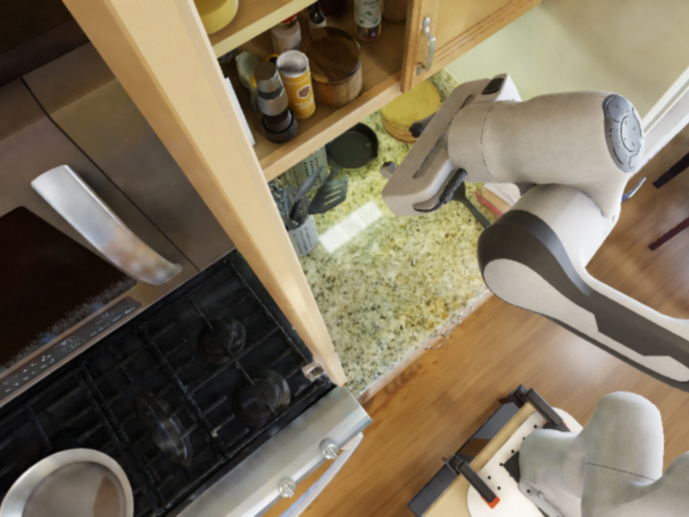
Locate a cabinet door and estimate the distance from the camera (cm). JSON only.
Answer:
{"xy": [204, 131], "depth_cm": 11.2}

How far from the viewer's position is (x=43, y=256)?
49.6 cm

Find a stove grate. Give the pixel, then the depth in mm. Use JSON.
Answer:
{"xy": [98, 411], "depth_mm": 1155}

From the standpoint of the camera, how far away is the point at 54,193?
42.9 centimetres

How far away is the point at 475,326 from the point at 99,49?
215.5cm

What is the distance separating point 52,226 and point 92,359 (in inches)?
34.87

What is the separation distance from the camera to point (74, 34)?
15.29 inches

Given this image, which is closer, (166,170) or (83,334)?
(166,170)

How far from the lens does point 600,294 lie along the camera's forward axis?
420mm

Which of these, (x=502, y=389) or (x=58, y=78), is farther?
(x=502, y=389)

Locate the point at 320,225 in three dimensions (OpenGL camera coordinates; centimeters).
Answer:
(-6.2, 8.9, -133.7)

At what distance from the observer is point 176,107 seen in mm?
102

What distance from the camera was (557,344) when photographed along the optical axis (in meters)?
2.081

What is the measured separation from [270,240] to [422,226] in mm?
1174

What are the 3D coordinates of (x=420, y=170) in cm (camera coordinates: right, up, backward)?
(8.8, 10.1, -55.2)

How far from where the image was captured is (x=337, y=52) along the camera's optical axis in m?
0.810

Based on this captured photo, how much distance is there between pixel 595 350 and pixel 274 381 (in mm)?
1553

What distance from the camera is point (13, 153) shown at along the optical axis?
1.269ft

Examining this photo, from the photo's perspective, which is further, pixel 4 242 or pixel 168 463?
pixel 168 463

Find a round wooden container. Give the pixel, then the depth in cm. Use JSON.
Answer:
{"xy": [351, 88], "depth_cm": 82.5}
